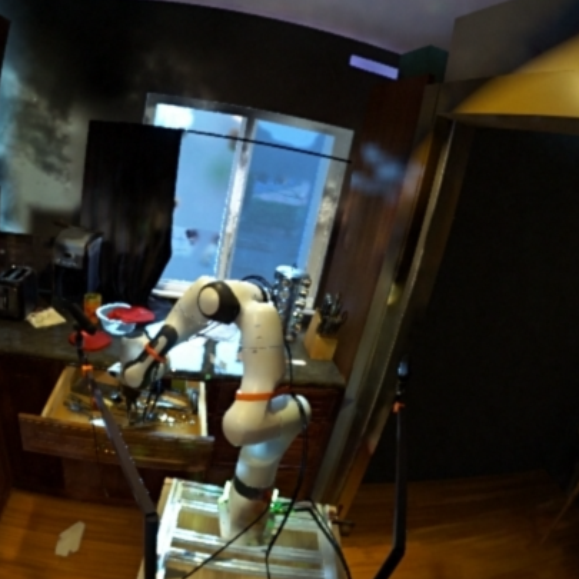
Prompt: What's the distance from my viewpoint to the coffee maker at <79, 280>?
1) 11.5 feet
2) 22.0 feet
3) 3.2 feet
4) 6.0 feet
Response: 4)

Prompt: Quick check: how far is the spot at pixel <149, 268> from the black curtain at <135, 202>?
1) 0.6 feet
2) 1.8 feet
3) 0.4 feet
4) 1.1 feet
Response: 4)

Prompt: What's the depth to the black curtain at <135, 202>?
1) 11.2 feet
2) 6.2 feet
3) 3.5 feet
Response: 2)

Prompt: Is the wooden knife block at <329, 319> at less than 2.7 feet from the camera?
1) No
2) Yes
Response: 1)

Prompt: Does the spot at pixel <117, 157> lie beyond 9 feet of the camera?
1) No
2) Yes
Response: 1)

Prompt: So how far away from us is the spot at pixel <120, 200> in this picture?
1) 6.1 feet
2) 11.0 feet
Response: 1)

